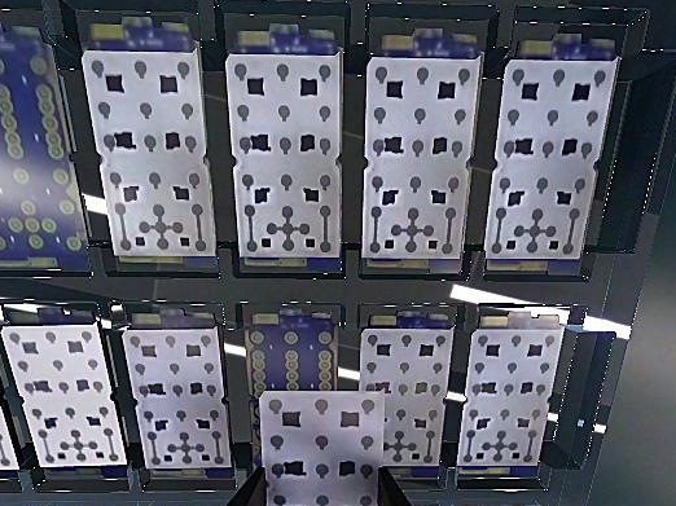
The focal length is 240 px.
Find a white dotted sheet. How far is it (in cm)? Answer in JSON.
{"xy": [336, 496], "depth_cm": 9.0}
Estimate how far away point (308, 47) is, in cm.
9.3
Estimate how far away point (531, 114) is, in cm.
9.8
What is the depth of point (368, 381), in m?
0.119
